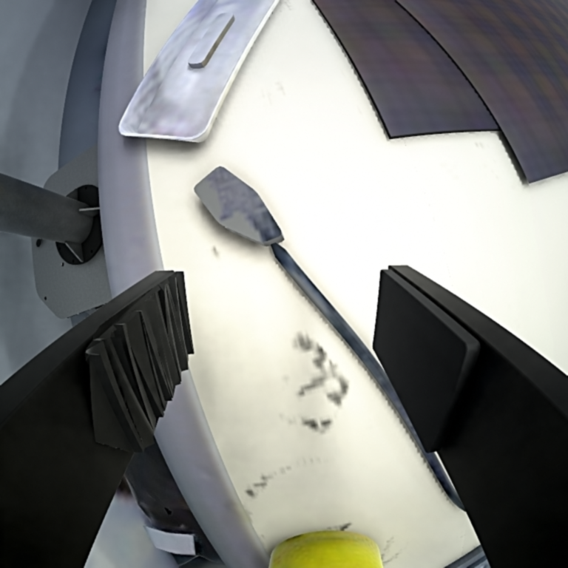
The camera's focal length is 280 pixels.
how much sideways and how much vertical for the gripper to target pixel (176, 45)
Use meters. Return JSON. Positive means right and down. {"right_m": -0.094, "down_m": -0.183}
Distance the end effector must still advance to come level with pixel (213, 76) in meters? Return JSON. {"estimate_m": 0.142}
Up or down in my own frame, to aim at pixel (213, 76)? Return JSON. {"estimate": "up"}
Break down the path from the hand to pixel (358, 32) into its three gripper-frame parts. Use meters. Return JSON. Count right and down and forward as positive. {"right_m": 0.064, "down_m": -0.185, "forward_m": 0.145}
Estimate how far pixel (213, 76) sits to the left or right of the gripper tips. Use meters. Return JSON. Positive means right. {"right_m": -0.055}
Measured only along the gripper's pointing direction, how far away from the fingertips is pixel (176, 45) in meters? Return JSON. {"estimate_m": 0.155}
